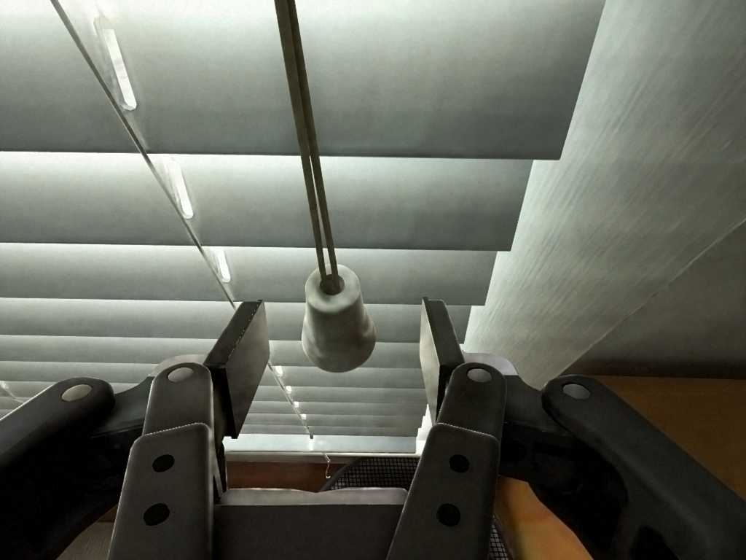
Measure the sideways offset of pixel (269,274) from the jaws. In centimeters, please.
Left: 3.4cm.
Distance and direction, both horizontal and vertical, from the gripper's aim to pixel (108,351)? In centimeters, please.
Left: 15.1cm, down: 7.3cm.
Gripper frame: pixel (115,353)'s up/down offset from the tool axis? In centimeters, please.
Down: 7.4cm.
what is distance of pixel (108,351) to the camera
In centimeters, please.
25.7cm.
